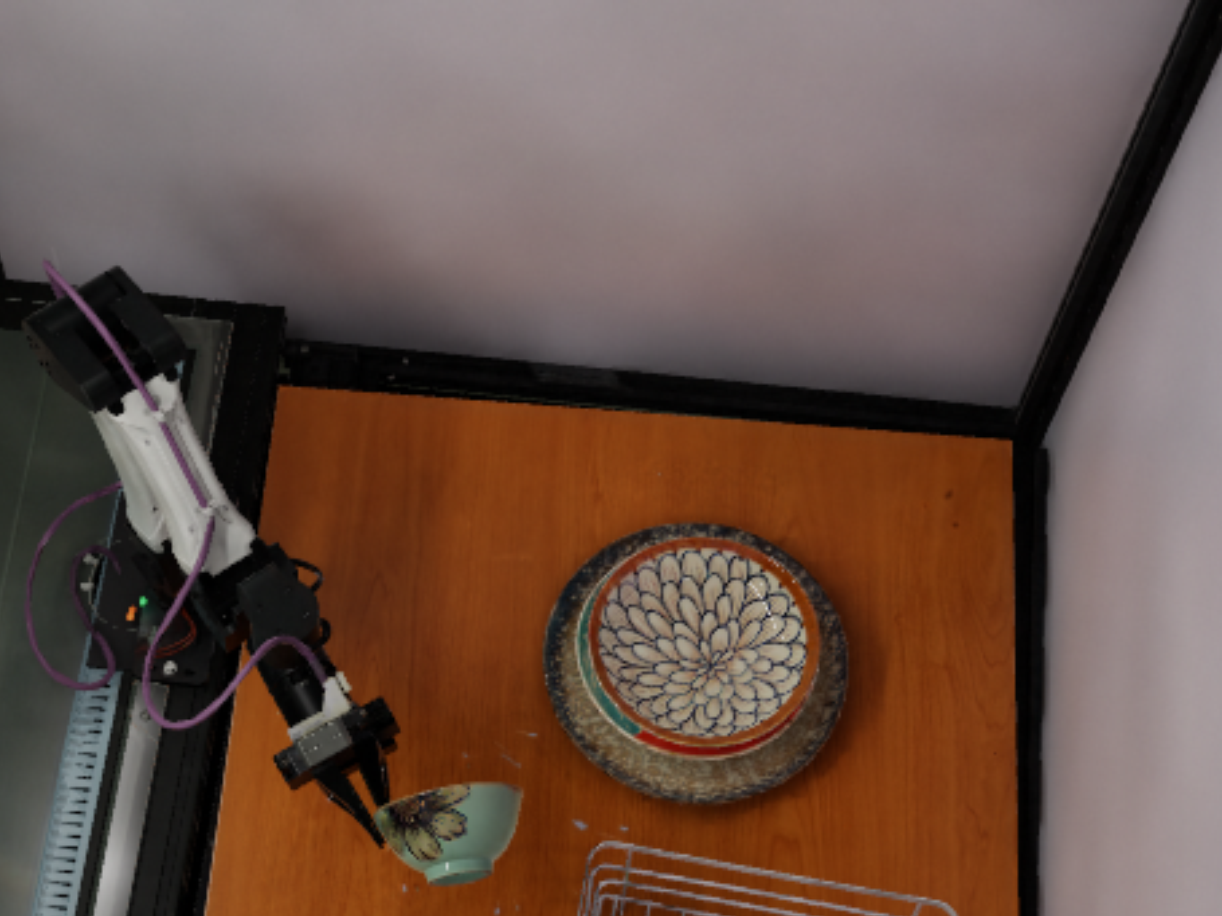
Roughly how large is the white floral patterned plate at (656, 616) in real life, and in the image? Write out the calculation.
True size ~ 20.5 cm
Endpoints: (588, 642), (821, 642)
Size in pixels = 821 - 588 = 233 px
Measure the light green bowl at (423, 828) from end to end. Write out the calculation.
True size ~ 10.1 cm
Endpoints: (389, 846), (515, 825)
Size in pixels = sqrt((515 - 389)**2 + (846 - 825)**2) = 128 px
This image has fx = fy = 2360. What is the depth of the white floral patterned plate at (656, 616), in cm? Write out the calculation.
Depth = focal length * true size / size in pixels = 2360 * 20.5 / 233 = 207.6 cm
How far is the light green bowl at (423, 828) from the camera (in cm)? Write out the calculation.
Depth = focal length * true size / size in pixels = 2360 * 10.1 / 128 = 186.2 cm
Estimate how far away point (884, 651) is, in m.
2.150
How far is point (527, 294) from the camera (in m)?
2.249
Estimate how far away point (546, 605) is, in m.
2.186
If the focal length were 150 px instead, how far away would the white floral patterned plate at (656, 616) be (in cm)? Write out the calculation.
Depth = focal length * true size / size in pixels = 150 * 20.5 / 233 = 13.2 cm
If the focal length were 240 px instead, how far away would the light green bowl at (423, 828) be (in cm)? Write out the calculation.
Depth = focal length * true size / size in pixels = 240 * 10.1 / 128 = 18.9 cm
